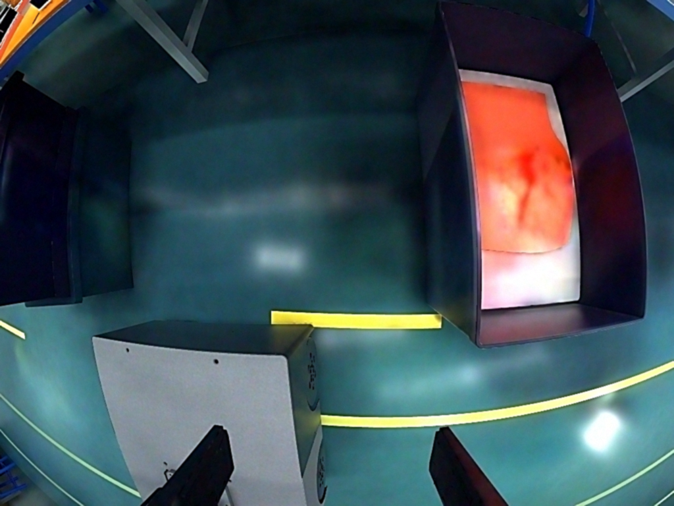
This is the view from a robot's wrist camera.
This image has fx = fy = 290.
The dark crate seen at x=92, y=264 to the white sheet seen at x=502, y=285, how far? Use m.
1.124 metres.
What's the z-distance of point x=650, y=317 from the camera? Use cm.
67.2 centimetres.
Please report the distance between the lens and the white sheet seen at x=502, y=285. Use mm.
576 millimetres.
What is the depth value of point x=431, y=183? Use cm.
67.7 centimetres.
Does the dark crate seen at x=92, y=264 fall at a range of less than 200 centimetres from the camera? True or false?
True.
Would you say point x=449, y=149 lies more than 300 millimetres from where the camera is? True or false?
True.
